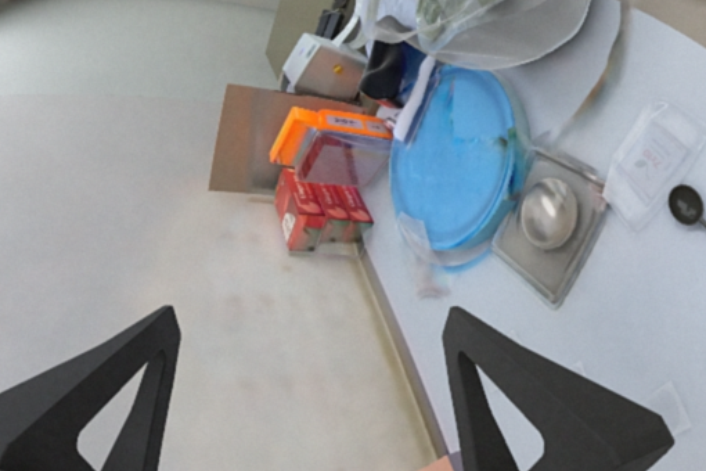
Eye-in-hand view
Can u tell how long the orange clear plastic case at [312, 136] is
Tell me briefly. 24.1 cm.
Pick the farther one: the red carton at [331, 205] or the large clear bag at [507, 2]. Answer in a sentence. I'd go with the red carton.
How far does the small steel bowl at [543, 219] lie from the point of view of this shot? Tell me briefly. Roughly 41.9 cm from the viewpoint.
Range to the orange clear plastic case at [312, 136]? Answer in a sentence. The depth is 71.8 cm.
